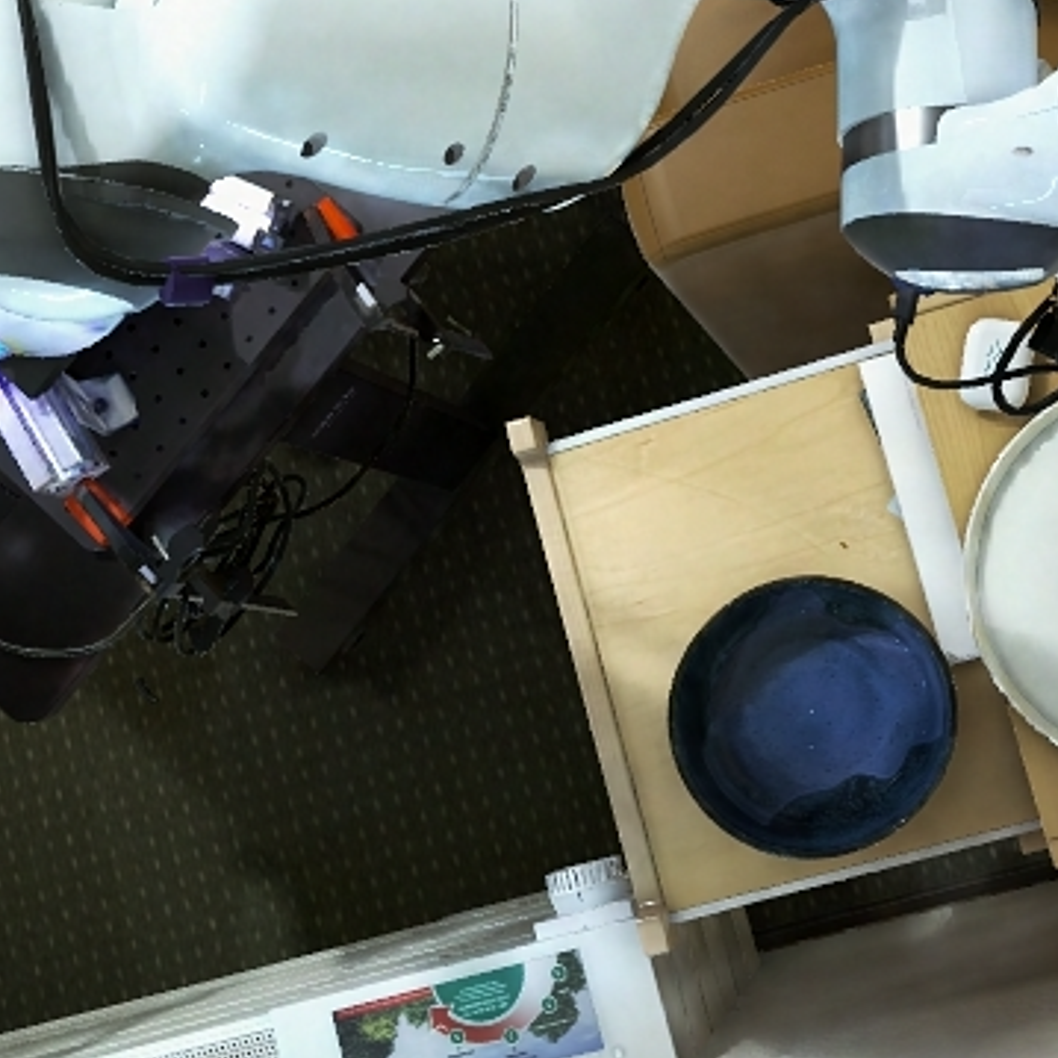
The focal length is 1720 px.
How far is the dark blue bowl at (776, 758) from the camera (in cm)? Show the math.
Real size ~ 18.6 cm
Edge pixels: (748, 845), (876, 589)
Apparent size = sqrt((876 - 748)**2 + (845 - 589)**2) = 286 px
Distance from the camera = focal length * real size / apparent size = 1720 * 18.6 / 286 = 111.9 cm
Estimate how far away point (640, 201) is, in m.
1.239
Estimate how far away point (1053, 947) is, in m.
1.387
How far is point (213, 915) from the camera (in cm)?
198.1
